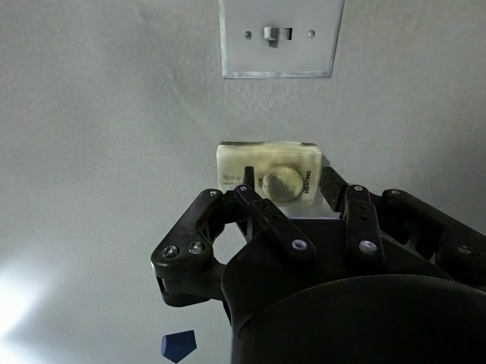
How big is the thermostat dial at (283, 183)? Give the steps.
True size ≈ 4.3 cm
Endpoints: (263, 190), (302, 177)
Apparent size = sqrt((302 - 263)^2 + (190 - 177)^2) = 41 px
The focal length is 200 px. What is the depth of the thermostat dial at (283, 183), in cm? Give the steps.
Depth = focal length * true size / apparent size = 200 * 4.3 / 41 = 21.0 cm
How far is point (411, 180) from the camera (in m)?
0.259
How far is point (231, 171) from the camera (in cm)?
21.3
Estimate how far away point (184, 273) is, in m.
0.075
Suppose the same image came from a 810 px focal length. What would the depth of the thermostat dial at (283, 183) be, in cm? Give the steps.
Depth = focal length * true size / apparent size = 810 * 4.3 / 41 = 85.0 cm
